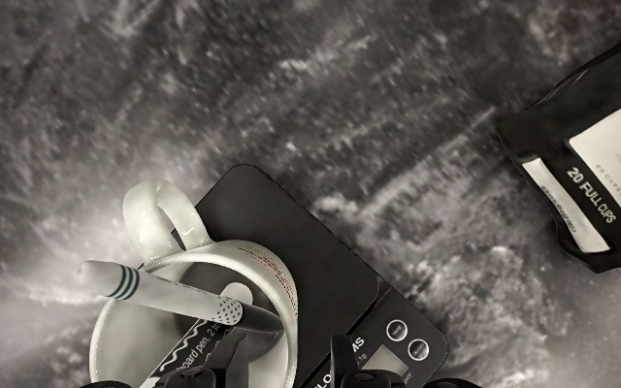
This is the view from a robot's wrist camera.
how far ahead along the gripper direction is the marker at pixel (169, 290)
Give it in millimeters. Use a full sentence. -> To be level with the marker at pixel (169, 290), the gripper must still advance 10 mm.
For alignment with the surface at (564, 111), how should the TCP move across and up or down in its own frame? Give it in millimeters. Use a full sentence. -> To line the gripper up with the surface at (564, 111) in its own frame, it should move 158 mm right and 117 mm up.
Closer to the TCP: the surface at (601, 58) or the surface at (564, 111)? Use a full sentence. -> Comparing distances from the fingertips to the surface at (601, 58) and to the surface at (564, 111), the shorter one belongs to the surface at (564, 111).
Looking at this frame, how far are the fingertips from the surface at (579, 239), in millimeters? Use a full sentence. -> The distance from the fingertips to the surface at (579, 239) is 226 mm.
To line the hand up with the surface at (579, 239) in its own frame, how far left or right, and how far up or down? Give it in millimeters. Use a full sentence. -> To center the surface at (579, 239) on the tool axis, the gripper moves 188 mm right and 40 mm up.
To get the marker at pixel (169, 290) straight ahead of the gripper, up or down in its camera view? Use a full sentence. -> For the fingers to point right at the marker at pixel (169, 290), the wrist-cam view says move up.
